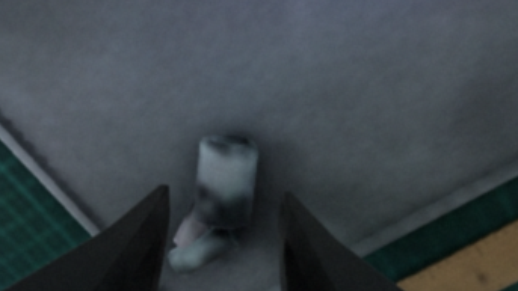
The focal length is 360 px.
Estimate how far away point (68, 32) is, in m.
0.12
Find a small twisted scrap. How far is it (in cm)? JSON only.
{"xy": [222, 202], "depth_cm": 11.4}
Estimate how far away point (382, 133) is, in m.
0.12
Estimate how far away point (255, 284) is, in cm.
14.6
